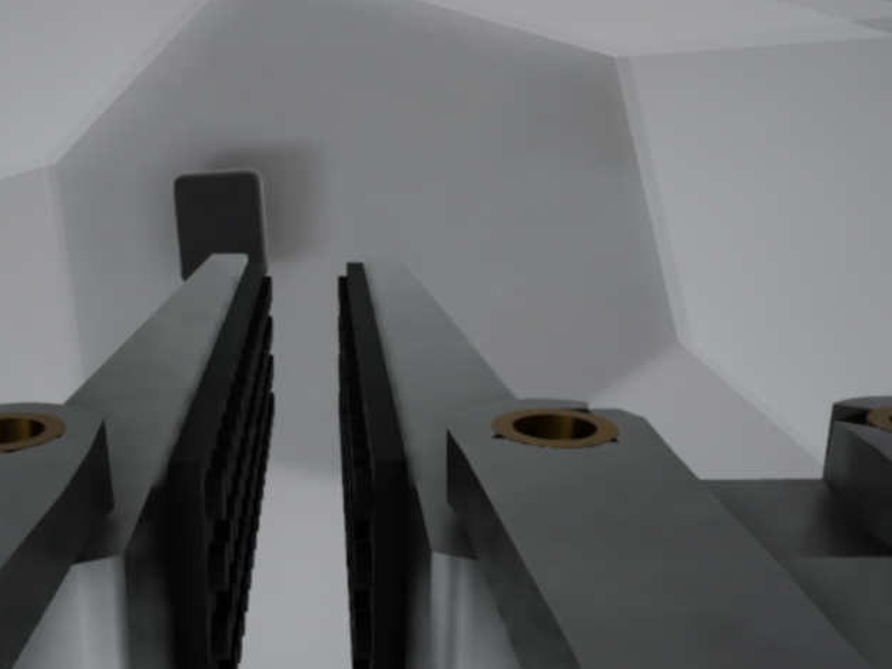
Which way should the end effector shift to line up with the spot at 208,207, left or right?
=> Left
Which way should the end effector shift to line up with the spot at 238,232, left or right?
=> Left
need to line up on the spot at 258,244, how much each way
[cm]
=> 0.9 centimetres to the left / 0.4 centimetres up
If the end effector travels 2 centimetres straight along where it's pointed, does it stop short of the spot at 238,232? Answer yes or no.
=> Yes
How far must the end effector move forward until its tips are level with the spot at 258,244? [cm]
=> 5.4 centimetres
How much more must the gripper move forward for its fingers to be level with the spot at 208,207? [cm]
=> 5.4 centimetres
